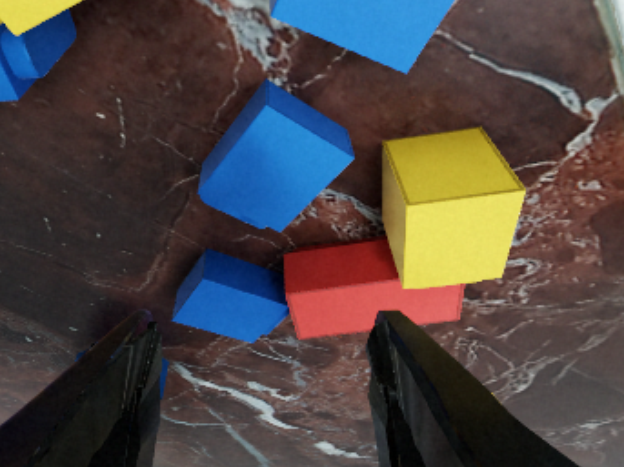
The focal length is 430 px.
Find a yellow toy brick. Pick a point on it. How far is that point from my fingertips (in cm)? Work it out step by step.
Where the fingertips would meet: pixel (264, 336), depth ≈ 8.8 cm
Yellow toy brick: pixel (455, 231), depth ≈ 12.5 cm
Forward = object depth − fingertip depth = 12.5 − 8.8 = 3.7 cm
Right of the fingertips ≈ 5.4 cm
Down from the fingertips ≈ -1.7 cm
Straight-line distance = √(forward² + right² + down²) = √(3.7² + 5.4² + (-1.7)²) = 6.8 cm
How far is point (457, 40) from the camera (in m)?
0.121
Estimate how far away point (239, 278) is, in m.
0.171
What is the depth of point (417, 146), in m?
0.138
